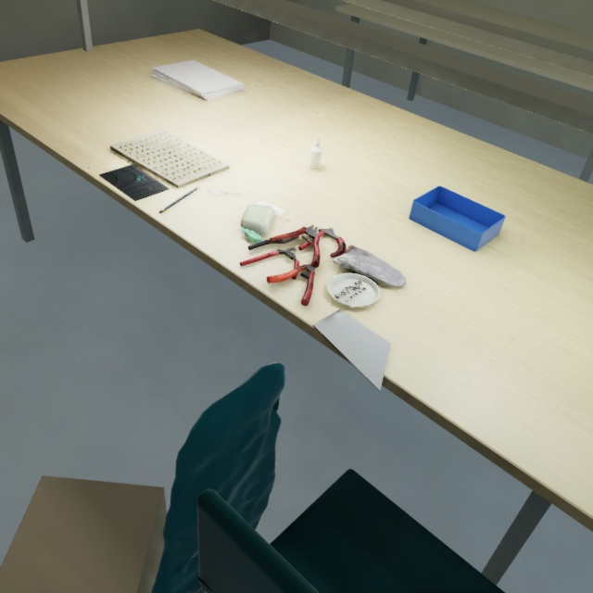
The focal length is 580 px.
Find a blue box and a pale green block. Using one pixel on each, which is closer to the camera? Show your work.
Blue box: at (460, 211), depth: about 161.4 cm
Pale green block: at (254, 214), depth: about 146.2 cm
Depths: 146.2 < 161.4
Closer: pale green block
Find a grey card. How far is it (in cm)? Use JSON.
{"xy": [366, 343], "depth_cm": 116.9}
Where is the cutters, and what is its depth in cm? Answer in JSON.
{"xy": [302, 230], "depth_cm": 143.8}
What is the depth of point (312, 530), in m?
1.150
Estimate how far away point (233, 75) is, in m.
2.337
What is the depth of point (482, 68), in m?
1.152
